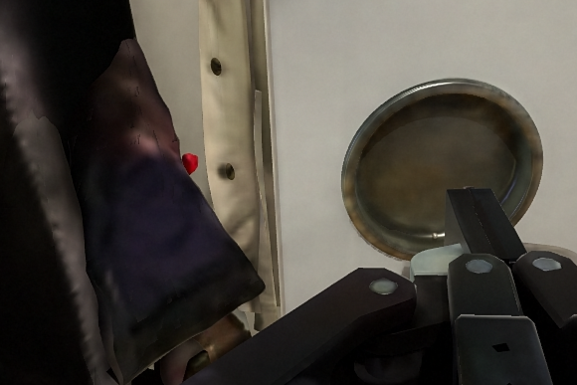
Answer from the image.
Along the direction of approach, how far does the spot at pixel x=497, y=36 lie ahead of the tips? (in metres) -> 0.031 metres
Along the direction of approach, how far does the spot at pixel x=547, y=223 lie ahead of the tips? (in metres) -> 0.042 metres
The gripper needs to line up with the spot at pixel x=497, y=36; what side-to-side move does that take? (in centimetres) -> right: 1.3 centimetres
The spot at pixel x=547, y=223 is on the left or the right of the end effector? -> right
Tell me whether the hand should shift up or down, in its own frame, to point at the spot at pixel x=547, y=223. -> down
